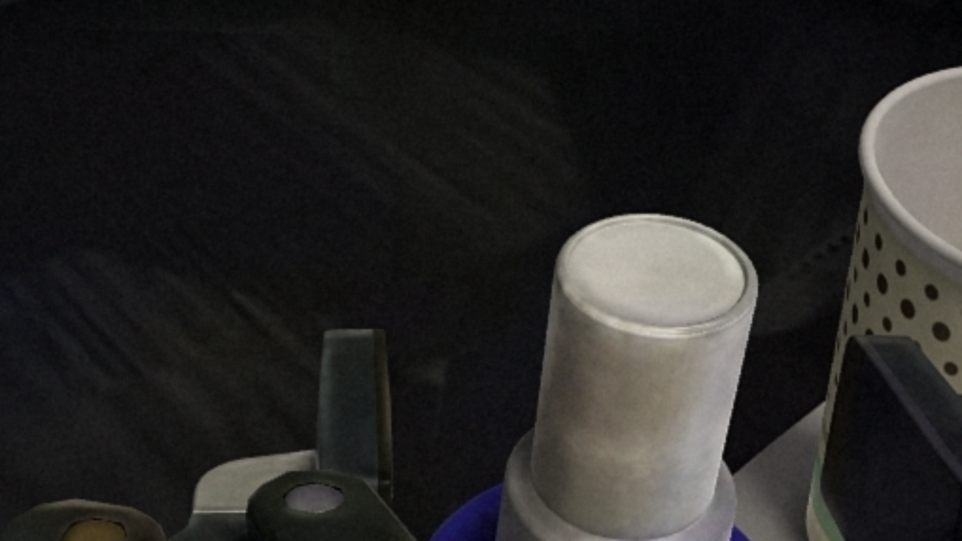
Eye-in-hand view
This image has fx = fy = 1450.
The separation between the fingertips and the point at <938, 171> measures two hundred fourteen millimetres.
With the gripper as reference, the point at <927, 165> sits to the right.
